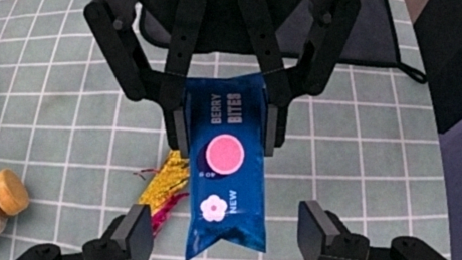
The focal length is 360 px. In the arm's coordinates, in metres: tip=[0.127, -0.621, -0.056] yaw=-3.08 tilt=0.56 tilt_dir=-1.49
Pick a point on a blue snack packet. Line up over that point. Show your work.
Blue snack packet: at (215, 106)
Where the gripper would land: (226, 234)
Error right in the image ~ -0.005 m
Error up in the image ~ 0.075 m
Image right, in the arm's axes = (cos(yaw), sin(yaw)) = (cos(-3.08), sin(-3.08)) = (-0.998, -0.062)
Image up, in the arm's axes = (-sin(yaw), cos(yaw)) = (0.062, -0.998)
Move = error right * image right + error up * image up = -0.005 * (-0.998, -0.062) + 0.075 * (0.062, -0.998) = (0.010, -0.075) m
New position = tip + move = (0.127, -0.621) + (0.010, -0.075) = (0.137, -0.696) m
Distance to move = sqrt(0.010**2 + (-0.075)**2) = 0.076 m
Lined up before moving (within 0.02 m)? 0.076 >= 0.02, so no
